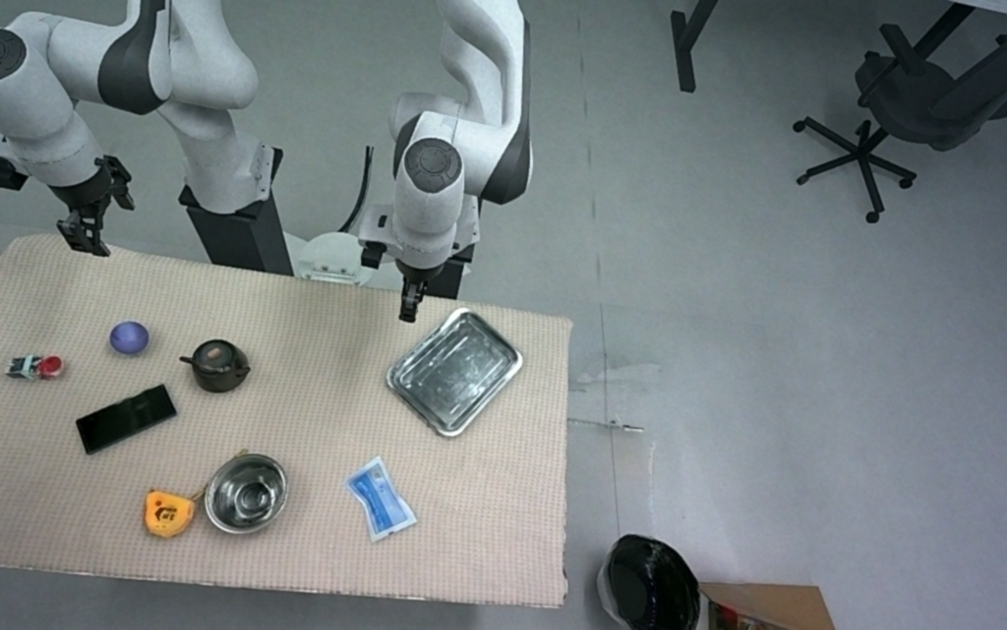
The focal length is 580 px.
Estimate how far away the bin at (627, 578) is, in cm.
167.6
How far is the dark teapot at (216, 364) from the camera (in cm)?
110.7
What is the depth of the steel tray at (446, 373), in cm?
127.8
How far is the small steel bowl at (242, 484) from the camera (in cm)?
105.8
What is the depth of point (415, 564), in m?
1.065
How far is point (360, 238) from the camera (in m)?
0.801
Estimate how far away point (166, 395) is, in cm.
111.4
